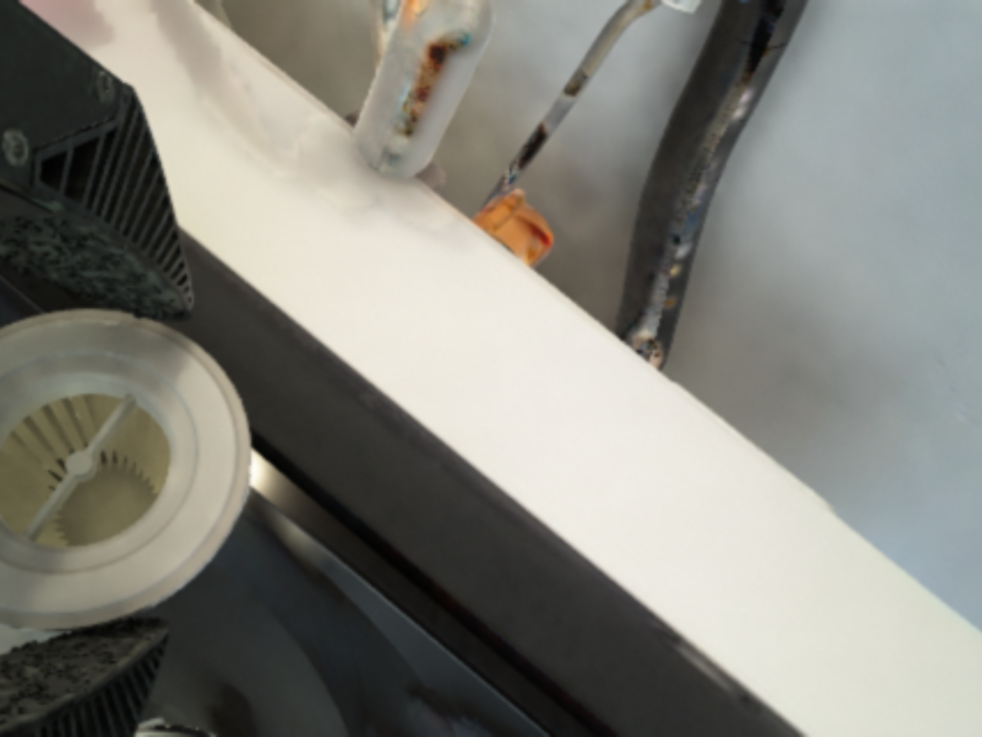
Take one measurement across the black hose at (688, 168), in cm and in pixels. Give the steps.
True span: about 3.7 cm
Edge pixels: (654, 155), (719, 180)
Span in the image = sqrt((719 - 654)^2 + (180 - 155)^2) = 70 px
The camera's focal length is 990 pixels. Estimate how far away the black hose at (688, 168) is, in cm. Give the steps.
Distance from the camera = focal length * true span / span in the image = 990 * 3.7 / 70 = 52.3 cm
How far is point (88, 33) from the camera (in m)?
0.409
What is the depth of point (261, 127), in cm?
41.3
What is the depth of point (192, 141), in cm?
39.8
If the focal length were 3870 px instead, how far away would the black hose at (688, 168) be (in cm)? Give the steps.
Distance from the camera = focal length * true span / span in the image = 3870 * 3.7 / 70 = 204.6 cm
